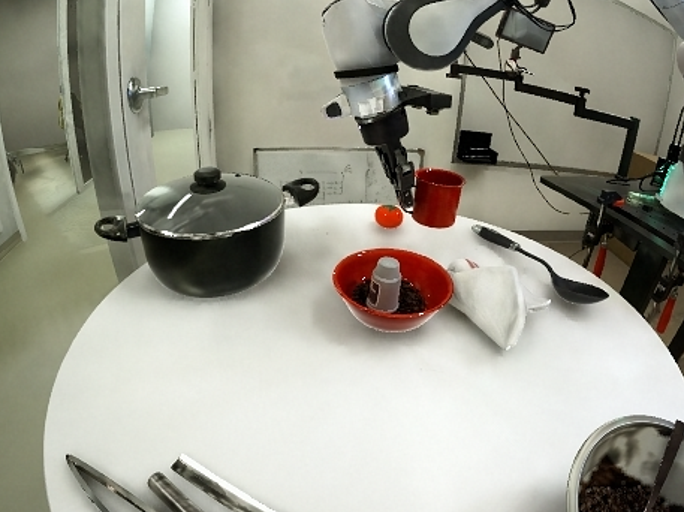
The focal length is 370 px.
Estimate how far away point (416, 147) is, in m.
1.93
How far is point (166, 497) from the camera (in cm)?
23.1
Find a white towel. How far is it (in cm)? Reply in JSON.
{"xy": [488, 289], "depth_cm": 48.5}
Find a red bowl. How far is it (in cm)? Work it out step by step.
Position in the image: (428, 280)
Edges: (336, 290), (453, 290)
Size in the image = 453 − 336 = 117 px
Real size ≈ 15.3 cm
Depth = focal length × real size / size in the image = 370 × 15.3 / 117 = 48.4 cm
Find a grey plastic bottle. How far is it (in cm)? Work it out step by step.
Position in the image: (377, 300)
Edges: (371, 283), (399, 286)
Size in the image = √((399 − 371)² + (286 − 283)²) = 28 px
Real size ≈ 3.8 cm
Depth = focal length × real size / size in the image = 370 × 3.8 / 28 = 50.2 cm
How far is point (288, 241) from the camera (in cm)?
68.3
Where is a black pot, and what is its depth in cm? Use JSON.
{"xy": [202, 261], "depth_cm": 47.0}
